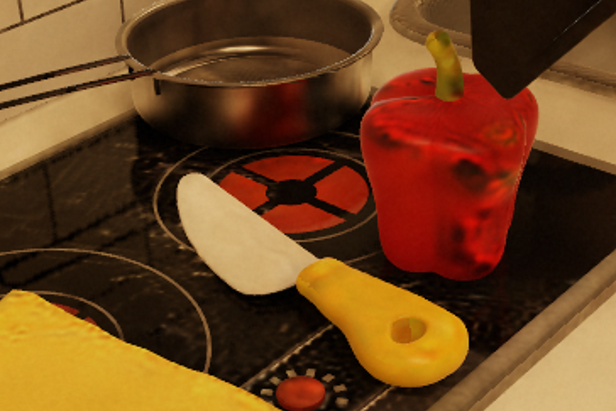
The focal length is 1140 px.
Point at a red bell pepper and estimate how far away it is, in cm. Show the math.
Position in the image: (454, 198)
Edges: (409, 270), (463, 72)
Apparent size = √((463 − 409)² + (270 − 72)²) = 205 px
True size ≈ 5.9 cm
Depth = focal length × true size / apparent size = 1140 × 5.9 / 205 = 32.8 cm
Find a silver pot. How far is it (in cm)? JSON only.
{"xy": [236, 44], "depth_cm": 47.3}
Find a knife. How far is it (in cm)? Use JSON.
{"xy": [403, 347], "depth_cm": 28.3}
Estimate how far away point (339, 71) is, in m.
0.394
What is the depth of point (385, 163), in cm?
30.5
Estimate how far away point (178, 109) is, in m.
0.399
